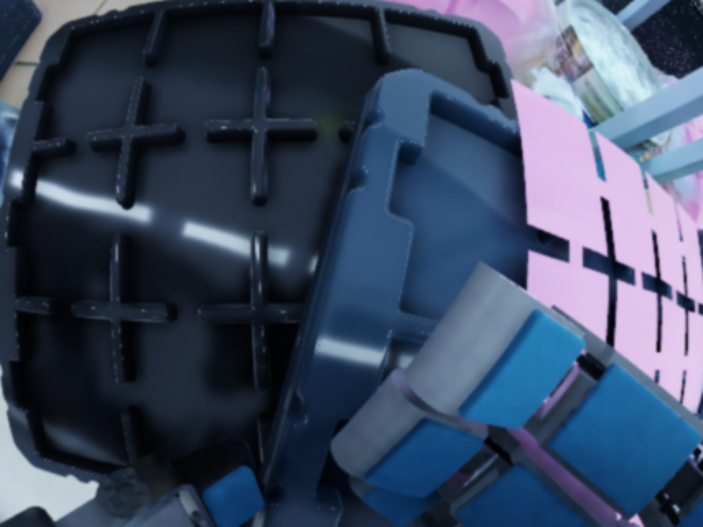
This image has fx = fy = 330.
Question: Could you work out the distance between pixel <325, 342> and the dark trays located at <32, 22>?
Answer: That's roughly 21.1 inches.

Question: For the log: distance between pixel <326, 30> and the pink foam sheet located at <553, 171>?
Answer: About 7.0 inches.

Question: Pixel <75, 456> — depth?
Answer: It's roughly 5.5 inches from the lens.

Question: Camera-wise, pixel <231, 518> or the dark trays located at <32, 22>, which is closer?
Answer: I'd say pixel <231, 518>.

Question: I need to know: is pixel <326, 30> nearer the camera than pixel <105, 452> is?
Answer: no

